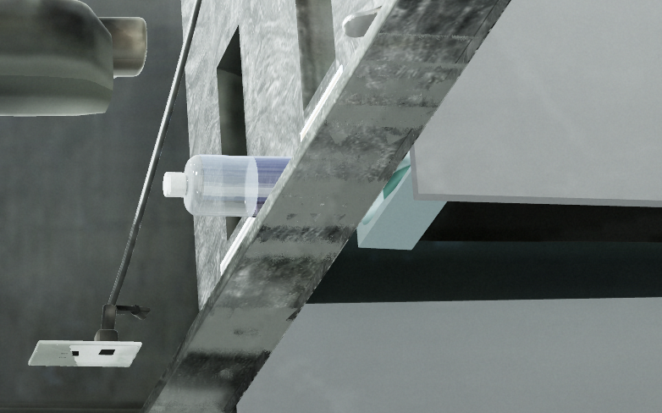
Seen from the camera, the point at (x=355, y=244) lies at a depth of 372 cm.
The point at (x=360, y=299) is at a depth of 386 cm.
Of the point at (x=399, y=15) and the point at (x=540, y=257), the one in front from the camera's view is the point at (x=399, y=15).
